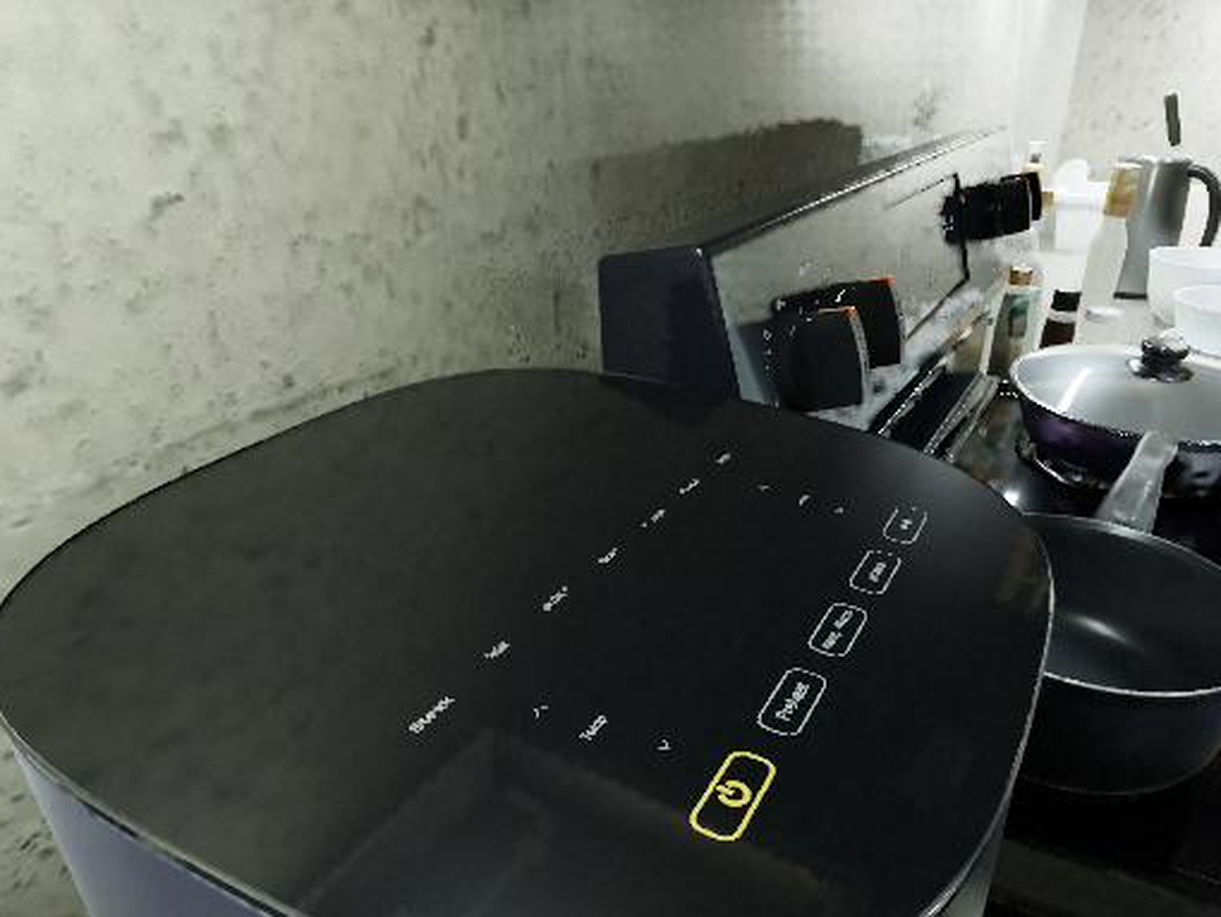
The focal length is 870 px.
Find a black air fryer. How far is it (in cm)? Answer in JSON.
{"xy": [805, 666], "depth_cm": 21.1}
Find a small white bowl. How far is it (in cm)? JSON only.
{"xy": [1162, 290], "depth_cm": 148.3}
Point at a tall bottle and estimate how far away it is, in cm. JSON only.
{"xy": [1097, 257], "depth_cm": 112.2}
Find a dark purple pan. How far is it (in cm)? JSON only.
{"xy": [1080, 446], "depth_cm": 80.4}
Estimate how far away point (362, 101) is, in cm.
34.2
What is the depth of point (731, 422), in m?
0.332
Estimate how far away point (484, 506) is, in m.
0.267
